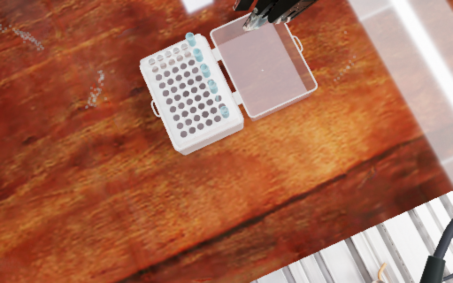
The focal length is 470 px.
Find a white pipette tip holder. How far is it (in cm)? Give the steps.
Location: (263, 60)
Opposite edges: (153, 111), (301, 44)
Apparent size = √((301 − 153)² + (111 − 44)²) = 162 px
Physical size ≈ 19.1 cm
Depth = focal length × physical size ÷ apparent size = 470 × 19.1 ÷ 162 = 55.4 cm
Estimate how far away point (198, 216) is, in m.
0.564
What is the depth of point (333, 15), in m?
0.599
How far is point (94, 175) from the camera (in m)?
0.584
